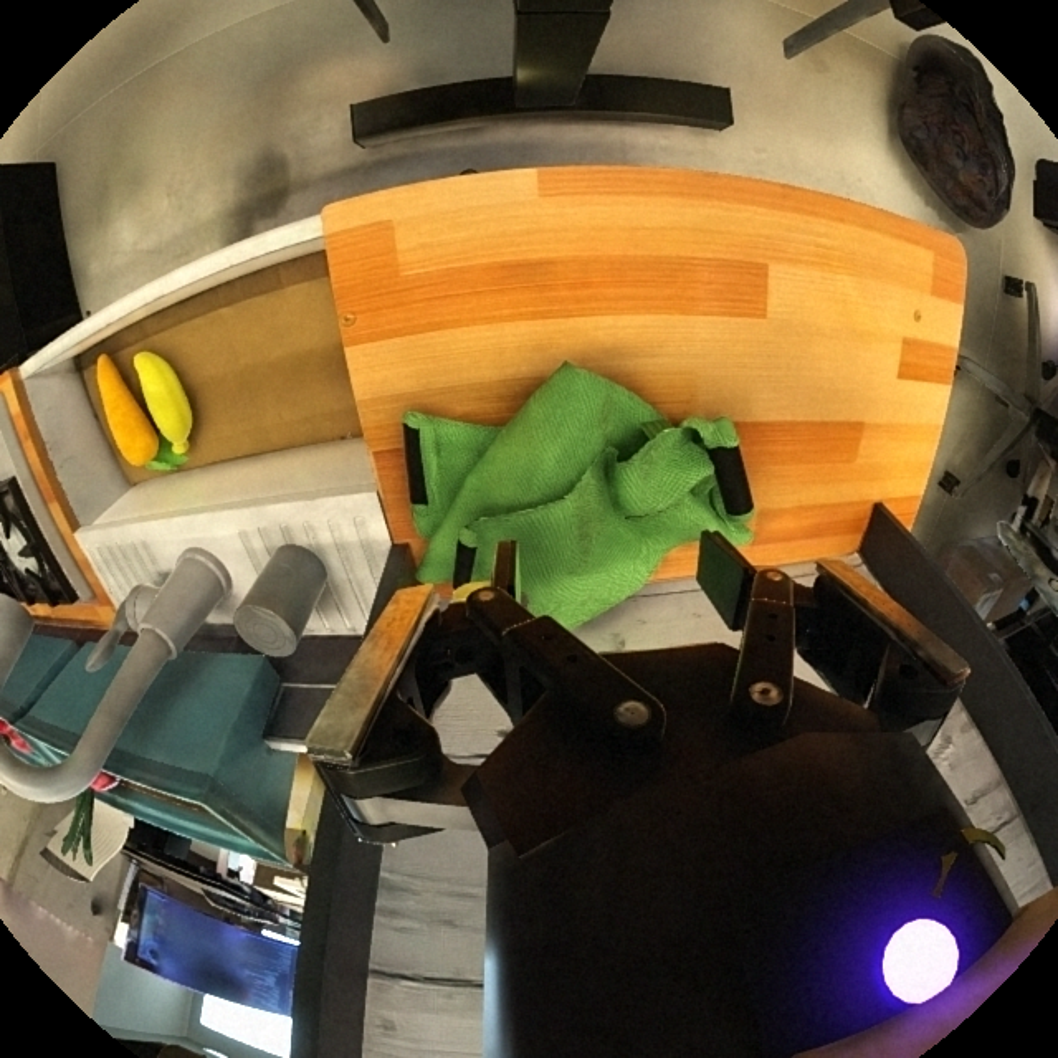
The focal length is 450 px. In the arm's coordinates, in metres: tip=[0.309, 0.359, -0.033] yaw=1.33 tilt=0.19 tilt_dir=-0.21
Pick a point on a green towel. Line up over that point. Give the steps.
Green towel: at (609, 470)
Going straight down, the gripper lands at: (589, 483)
Error right in the picture ~ 0.012 m
Error up in the picture ~ 0.001 m
Picture right, in the arm's axes = (cos(yaw), sin(yaw)) = (cos(1.33), sin(1.33)) = (0.238, 0.971)
Picture up, in the arm's axes = (-sin(yaw), cos(yaw)) = (-0.971, 0.238)
Move = error right * picture right + error up * picture up = 0.012 * (0.238, 0.971) + 0.001 * (-0.971, 0.238) = (0.002, 0.012) m
Goal = tip + move = (0.309, 0.359) + (0.002, 0.012) = (0.311, 0.371) m
Distance to move = sqrt(0.002**2 + 0.012**2) = 0.012 m
Lined up before the move (within 0.02 m)? 0.012 < 0.02, so yes
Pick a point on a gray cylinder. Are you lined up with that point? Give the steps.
Gray cylinder: at (273, 624)
Going straight down, the gripper lands at: (589, 483)
Error right in the picture ~ -0.179 m
Error up in the picture ~ -0.060 m
Picture right, in the arm's axes = (cos(yaw), sin(yaw)) = (cos(1.33), sin(1.33)) = (0.238, 0.971)
Picture up, in the arm's axes = (-sin(yaw), cos(yaw)) = (-0.971, 0.238)
Move = error right * picture right + error up * picture up = -0.179 * (0.238, 0.971) + (-0.060) * (-0.971, 0.238) = (0.016, -0.188) m
Goal = tip + move = (0.309, 0.359) + (0.016, -0.188) = (0.325, 0.171) m
Distance to move = sqrt(0.016**2 + (-0.188)**2) = 0.189 m
Lined up (within 0.02 m)? 0.189 >= 0.02, so no
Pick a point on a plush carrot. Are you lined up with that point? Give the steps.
Plush carrot: at (138, 430)
Going straight down, the gripper lands at: (589, 483)
Error right in the picture ~ -0.360 m
Error up in the picture ~ 0.036 m
Picture right, in the arm's axes = (cos(yaw), sin(yaw)) = (cos(1.33), sin(1.33)) = (0.238, 0.971)
Picture up, in the arm's axes = (-sin(yaw), cos(yaw)) = (-0.971, 0.238)
Move = error right * picture right + error up * picture up = -0.360 * (0.238, 0.971) + 0.036 * (-0.971, 0.238) = (-0.121, -0.341) m
Goal = tip + move = (0.309, 0.359) + (-0.121, -0.341) = (0.188, 0.018) m
Distance to move = sqrt((-0.121)**2 + (-0.341)**2) = 0.362 m
Lined up (within 0.02 m)? 0.362 >= 0.02, so no
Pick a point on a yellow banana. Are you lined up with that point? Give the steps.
Yellow banana: at (172, 404)
Going straight down, the gripper lands at: (589, 483)
Error right in the picture ~ -0.305 m
Error up in the picture ~ 0.050 m
Picture right, in the arm's axes = (cos(yaw), sin(yaw)) = (cos(1.33), sin(1.33)) = (0.238, 0.971)
Picture up, in the arm's axes = (-sin(yaw), cos(yaw)) = (-0.971, 0.238)
Move = error right * picture right + error up * picture up = -0.305 * (0.238, 0.971) + 0.050 * (-0.971, 0.238) = (-0.121, -0.284) m
Goal = tip + move = (0.309, 0.359) + (-0.121, -0.284) = (0.188, 0.075) m
Distance to move = sqrt((-0.121)**2 + (-0.284)**2) = 0.309 m
Lined up (within 0.02 m)? 0.309 >= 0.02, so no
